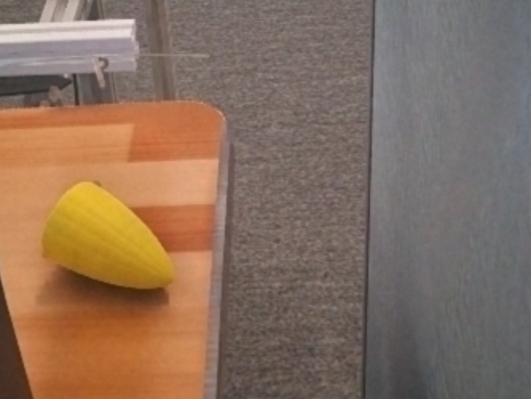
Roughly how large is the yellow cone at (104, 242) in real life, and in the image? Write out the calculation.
True size: about 4.7 cm
Edges: (53, 209), (168, 285)
Size in pixels = sqrt((168 - 53)^2 + (285 - 209)^2) = 138 px
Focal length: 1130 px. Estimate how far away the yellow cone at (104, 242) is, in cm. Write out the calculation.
Depth = focal length * true size / size in pixels = 1130 * 4.7 / 138 = 38.5 cm
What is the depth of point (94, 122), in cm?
49.0
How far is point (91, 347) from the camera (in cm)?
37.6
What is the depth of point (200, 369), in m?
0.363
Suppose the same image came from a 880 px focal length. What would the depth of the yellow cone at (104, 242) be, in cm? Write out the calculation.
Depth = focal length * true size / size in pixels = 880 * 4.7 / 138 = 30.0 cm
